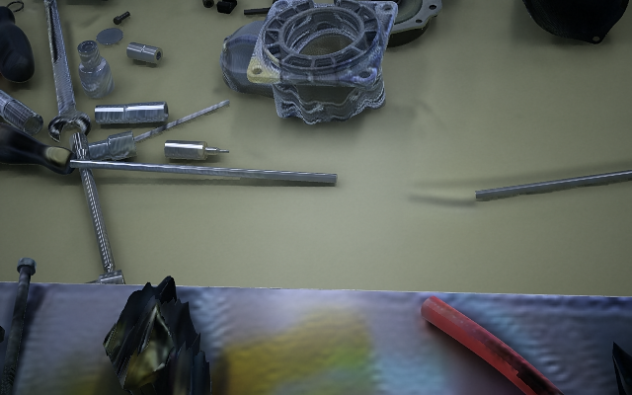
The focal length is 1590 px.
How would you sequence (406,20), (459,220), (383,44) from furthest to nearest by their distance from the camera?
(406,20) → (383,44) → (459,220)

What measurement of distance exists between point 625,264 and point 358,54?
0.229 metres

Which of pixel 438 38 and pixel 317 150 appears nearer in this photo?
pixel 317 150

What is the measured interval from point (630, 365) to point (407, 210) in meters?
0.255

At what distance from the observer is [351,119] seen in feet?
3.551

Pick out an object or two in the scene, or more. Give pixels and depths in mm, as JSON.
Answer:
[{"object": "long silver socket", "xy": [154, 111], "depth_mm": 1098}, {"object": "grey cast housing", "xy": [321, 42], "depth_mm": 1111}, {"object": "silver combination wrench", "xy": [61, 72], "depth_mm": 1157}, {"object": "red handled pliers", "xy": [494, 352], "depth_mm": 819}]

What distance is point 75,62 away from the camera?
117.5cm

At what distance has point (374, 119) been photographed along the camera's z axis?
107.9 centimetres

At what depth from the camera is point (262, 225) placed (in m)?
1.014

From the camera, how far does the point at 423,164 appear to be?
1038 mm

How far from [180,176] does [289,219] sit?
0.092 metres

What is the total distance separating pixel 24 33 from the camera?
117.7cm

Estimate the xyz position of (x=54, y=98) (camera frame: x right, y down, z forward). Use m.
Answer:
(-0.188, -0.072, 1.145)

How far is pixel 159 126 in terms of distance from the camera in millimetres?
1104

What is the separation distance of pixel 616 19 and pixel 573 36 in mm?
32

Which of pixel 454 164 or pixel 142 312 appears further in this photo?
pixel 454 164

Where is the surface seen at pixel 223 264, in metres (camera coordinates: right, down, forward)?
(-0.058, 0.042, 0.992)

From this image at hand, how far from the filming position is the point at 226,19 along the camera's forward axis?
3.908 ft
